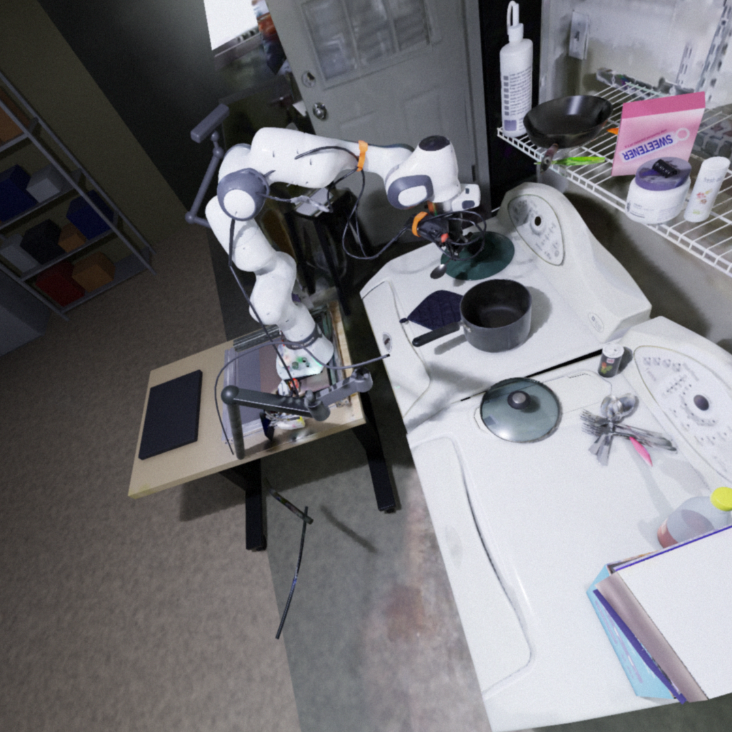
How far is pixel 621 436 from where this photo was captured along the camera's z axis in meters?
0.932

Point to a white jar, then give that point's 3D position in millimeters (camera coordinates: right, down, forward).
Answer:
(643, 206), at (559, -319, 866)

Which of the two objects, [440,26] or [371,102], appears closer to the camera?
[440,26]

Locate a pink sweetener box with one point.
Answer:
(665, 119)

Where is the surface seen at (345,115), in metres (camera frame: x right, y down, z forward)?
(-0.127, -1.448, 2.454)

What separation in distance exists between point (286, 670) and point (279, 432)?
109.5 centimetres

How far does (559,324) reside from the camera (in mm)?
1173

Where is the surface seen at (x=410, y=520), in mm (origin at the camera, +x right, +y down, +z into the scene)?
(205, 727, 1899)

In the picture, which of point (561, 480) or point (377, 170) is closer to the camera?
point (561, 480)

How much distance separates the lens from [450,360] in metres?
1.208

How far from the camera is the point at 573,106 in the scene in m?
1.193

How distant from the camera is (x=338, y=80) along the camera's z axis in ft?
7.564

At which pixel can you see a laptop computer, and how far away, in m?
[178, 413], 1.562 m

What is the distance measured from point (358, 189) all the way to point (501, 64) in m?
1.780

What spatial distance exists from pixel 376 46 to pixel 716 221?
1.803 metres

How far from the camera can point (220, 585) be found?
77.54 inches

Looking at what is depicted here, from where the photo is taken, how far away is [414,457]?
45.17 inches

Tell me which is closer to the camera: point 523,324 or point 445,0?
point 523,324

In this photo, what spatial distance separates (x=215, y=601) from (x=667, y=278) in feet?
7.613

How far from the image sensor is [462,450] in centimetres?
103.9
